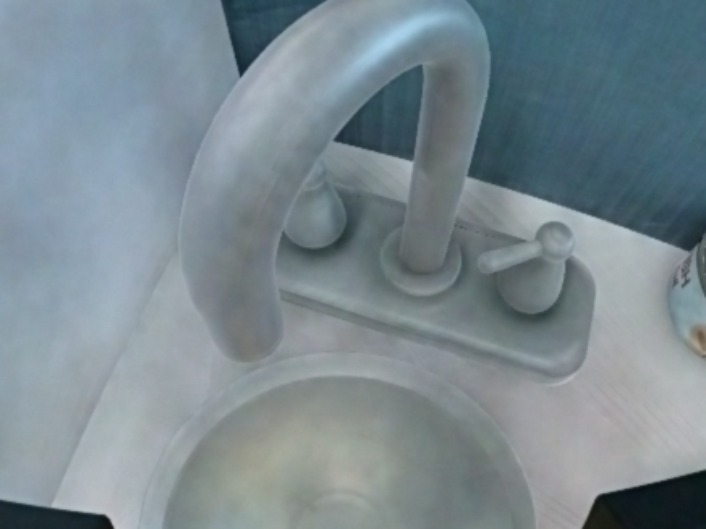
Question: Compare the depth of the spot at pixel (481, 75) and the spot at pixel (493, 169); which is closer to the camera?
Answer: spot at pixel (481, 75)

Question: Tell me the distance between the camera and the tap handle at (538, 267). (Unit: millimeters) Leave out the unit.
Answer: 189

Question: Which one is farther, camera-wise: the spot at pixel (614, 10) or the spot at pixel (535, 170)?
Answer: spot at pixel (535, 170)

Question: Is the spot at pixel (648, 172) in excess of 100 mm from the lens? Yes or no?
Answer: Yes.

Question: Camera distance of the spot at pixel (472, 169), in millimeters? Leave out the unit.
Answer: 259

